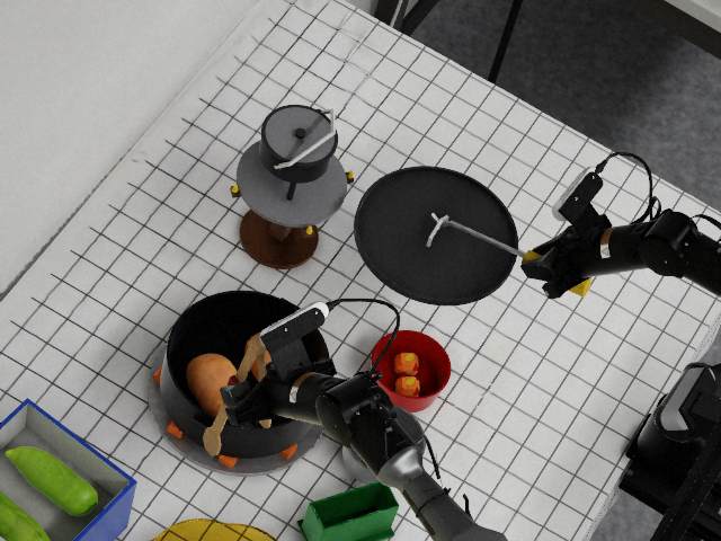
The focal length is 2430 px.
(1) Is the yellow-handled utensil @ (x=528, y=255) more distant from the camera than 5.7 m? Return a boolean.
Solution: false
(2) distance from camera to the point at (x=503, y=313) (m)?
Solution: 3.34
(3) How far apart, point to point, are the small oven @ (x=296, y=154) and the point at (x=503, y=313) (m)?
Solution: 0.40
